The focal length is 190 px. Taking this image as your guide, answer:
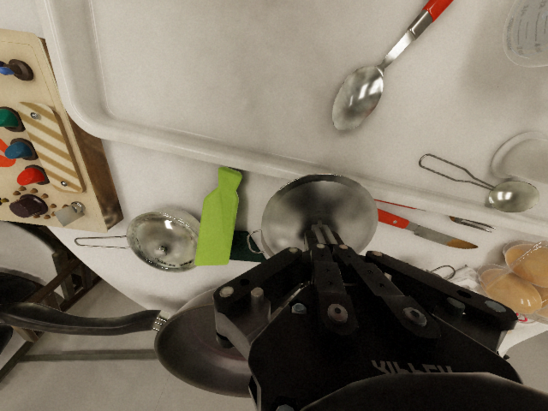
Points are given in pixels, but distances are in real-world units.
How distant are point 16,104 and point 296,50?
0.838 ft

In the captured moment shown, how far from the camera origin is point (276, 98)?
18.8 cm

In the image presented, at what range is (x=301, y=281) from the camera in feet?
0.383

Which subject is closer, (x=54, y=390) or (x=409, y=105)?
(x=409, y=105)

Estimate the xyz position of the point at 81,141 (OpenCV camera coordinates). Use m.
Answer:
(-0.197, -0.065, 0.193)

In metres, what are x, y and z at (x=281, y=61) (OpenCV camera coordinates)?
(0.007, -0.133, 0.174)

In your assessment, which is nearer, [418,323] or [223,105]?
[418,323]

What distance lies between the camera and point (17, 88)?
0.551ft

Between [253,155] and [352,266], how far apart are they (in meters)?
0.150

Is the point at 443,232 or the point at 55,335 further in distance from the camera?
the point at 55,335

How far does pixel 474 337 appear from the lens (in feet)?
0.234

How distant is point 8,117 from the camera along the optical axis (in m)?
0.171

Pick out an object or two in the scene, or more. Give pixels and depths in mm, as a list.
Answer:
- small steel ladle (510,192): 222 mm
- spoon (350,94): 182 mm
- knife (385,216): 244 mm

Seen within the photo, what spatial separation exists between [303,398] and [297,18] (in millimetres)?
238

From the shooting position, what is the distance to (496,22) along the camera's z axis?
0.523ft

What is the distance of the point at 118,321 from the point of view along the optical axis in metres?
0.274

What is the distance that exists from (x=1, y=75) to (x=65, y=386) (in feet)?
3.745

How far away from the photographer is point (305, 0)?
15.5 cm
